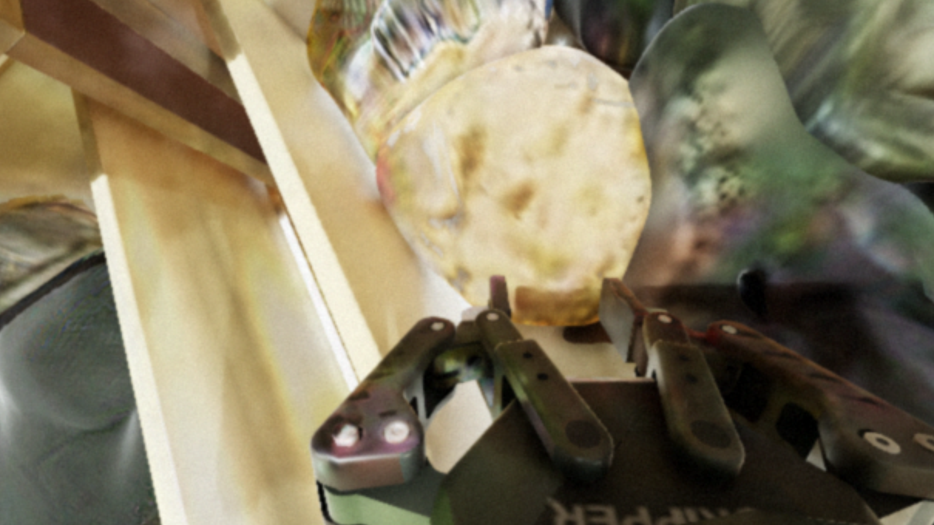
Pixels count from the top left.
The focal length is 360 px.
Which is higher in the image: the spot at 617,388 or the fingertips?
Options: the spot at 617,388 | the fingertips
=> the fingertips
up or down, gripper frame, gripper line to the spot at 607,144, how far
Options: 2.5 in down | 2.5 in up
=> 2.5 in up
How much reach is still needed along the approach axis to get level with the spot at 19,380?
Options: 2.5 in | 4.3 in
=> 2.5 in
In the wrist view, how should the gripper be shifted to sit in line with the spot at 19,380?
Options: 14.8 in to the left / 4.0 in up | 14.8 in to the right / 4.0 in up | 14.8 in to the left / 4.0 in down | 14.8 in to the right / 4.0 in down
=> 14.8 in to the left / 4.0 in down
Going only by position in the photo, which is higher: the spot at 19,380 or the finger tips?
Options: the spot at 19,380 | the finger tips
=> the finger tips
